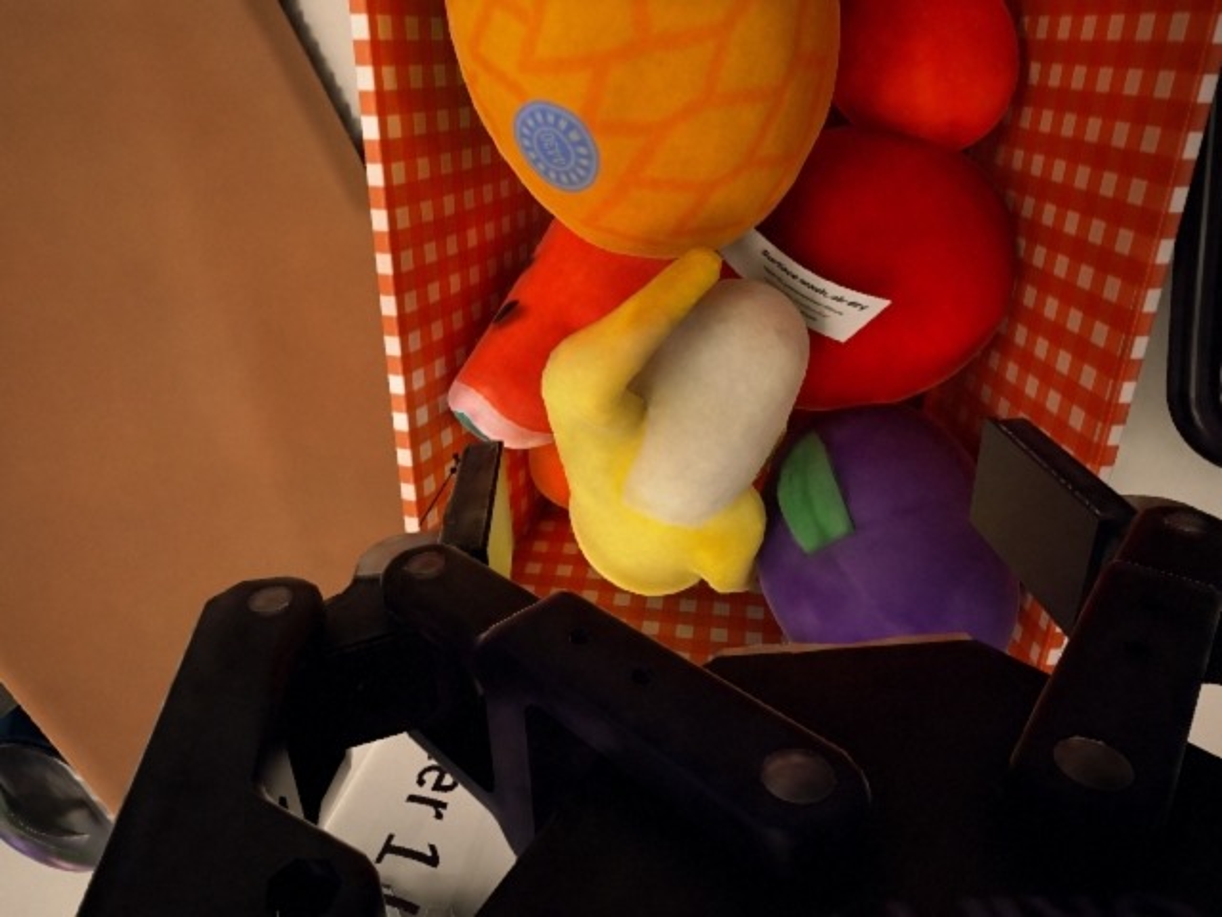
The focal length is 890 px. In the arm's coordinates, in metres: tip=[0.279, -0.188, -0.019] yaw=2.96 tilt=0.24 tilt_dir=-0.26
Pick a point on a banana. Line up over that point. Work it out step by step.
Banana: pixel (680, 455)
Where the gripper would land: (740, 389)
Error right in the picture: about -0.013 m
Error up in the picture: about -0.017 m
Picture right, in the arm's axes = (cos(yaw), sin(yaw)) = (cos(2.96), sin(2.96)) = (-0.984, 0.181)
Picture up, in the arm's axes = (-sin(yaw), cos(yaw)) = (-0.181, -0.984)
Move = error right * picture right + error up * picture up = -0.013 * (-0.984, 0.181) + (-0.017) * (-0.181, -0.984) = (0.016, 0.014) m
Target = tip + move = (0.279, -0.188) + (0.016, 0.014) = (0.295, -0.174) m
Distance to move = sqrt(0.016^2 + 0.014^2) = 0.021 m
Lined up before the move (within 0.02 m)? 0.021 >= 0.02, so no
